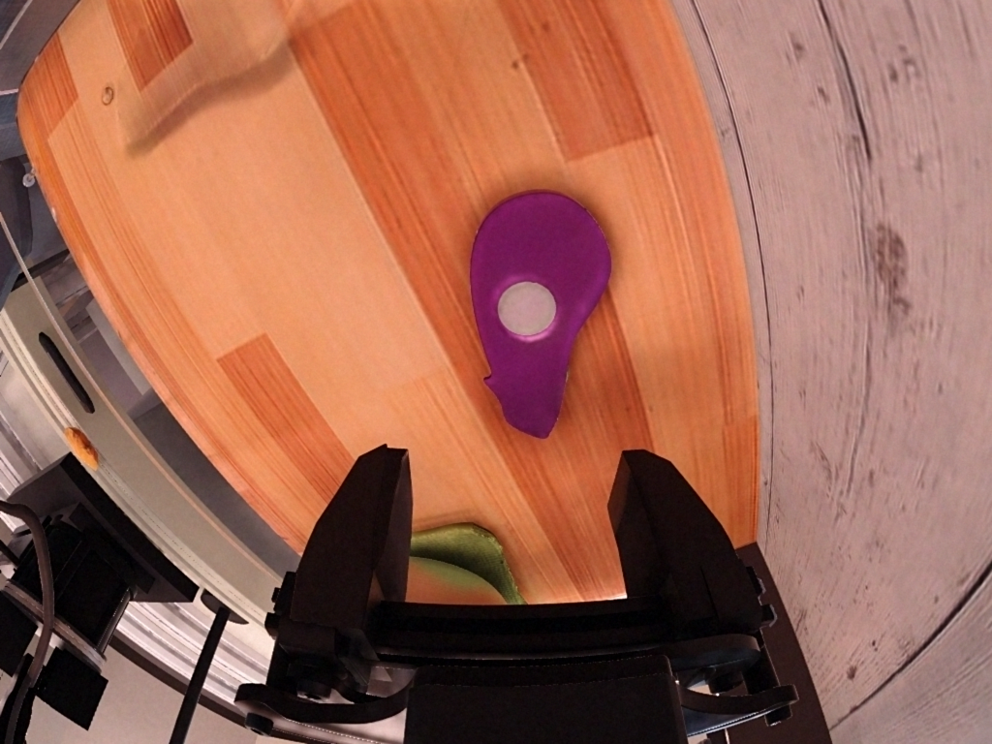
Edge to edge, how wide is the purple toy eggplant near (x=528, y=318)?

37 millimeters

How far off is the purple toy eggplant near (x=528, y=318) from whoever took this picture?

137 millimeters

